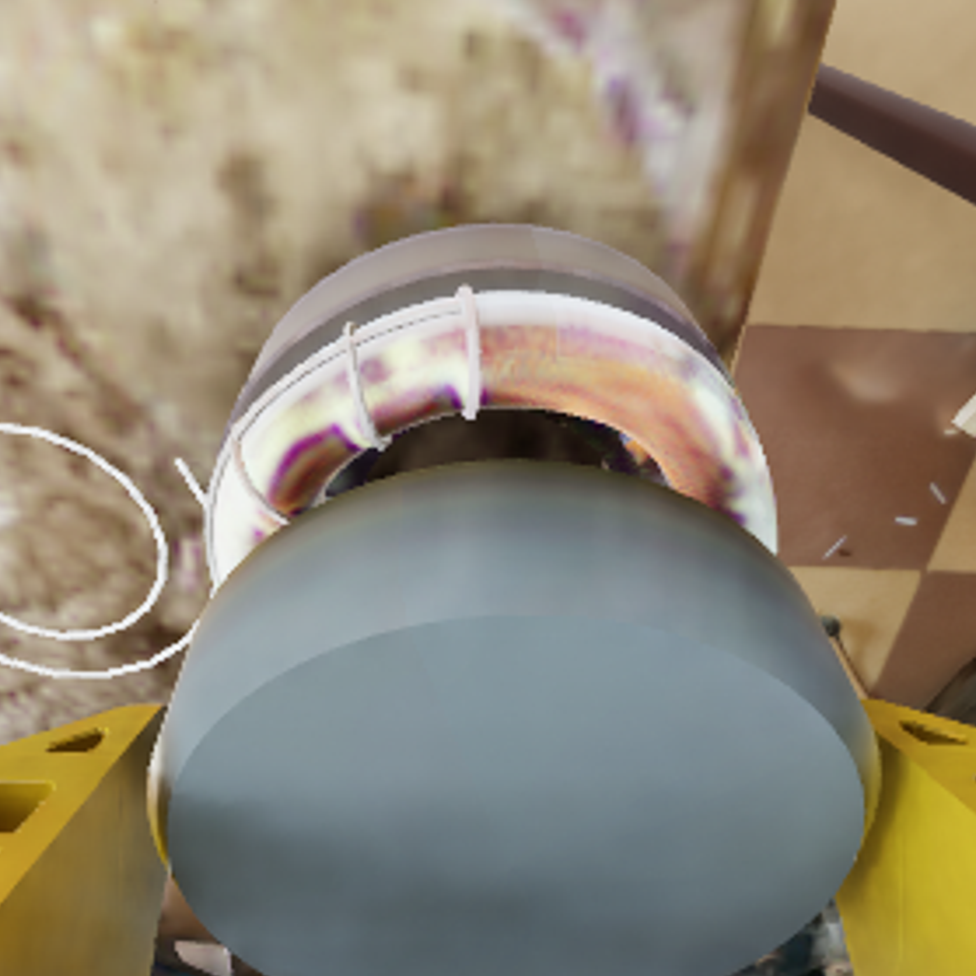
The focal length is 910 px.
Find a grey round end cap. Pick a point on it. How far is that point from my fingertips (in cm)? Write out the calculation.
Where the fingertips would meet: at (500, 742), depth ≈ 11.7 cm
Grey round end cap: at (557, 680), depth ≈ 8.2 cm
Forward = object depth − fingertip depth = 8.2 − 11.7 = -3.5 cm
Right of the fingertips ≈ 0.3 cm
Down from the fingertips ≈ -1.2 cm
Distance = √(forward² + right² + down²) = √((-3.5)² + 0.3² + (-1.2)²) = 3.7 cm
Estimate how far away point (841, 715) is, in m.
0.087
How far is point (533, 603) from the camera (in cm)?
7.8
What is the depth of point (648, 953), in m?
0.111
